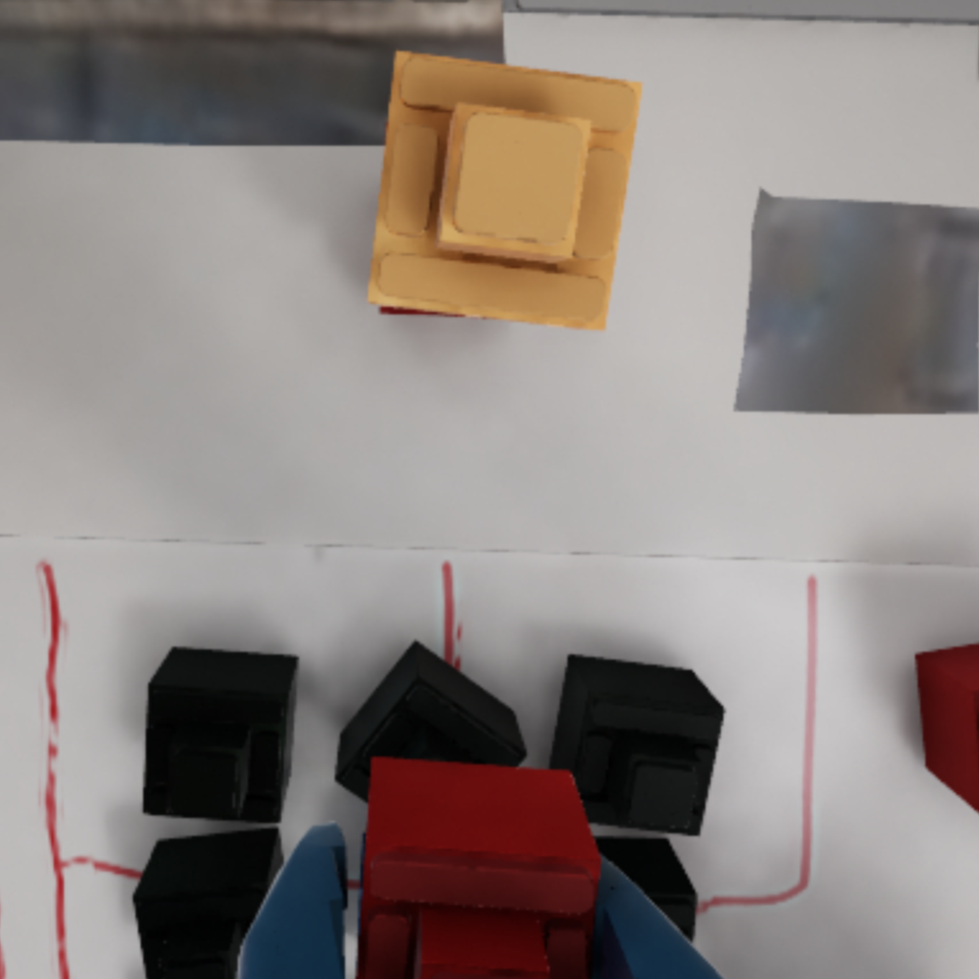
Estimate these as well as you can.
Should the hand be moved left or right to match up with the black block at (205, 770)?
left
How far forward, along the gripper's axis, is the black block at (205, 770) from the tips of the jaws (m)?
0.038
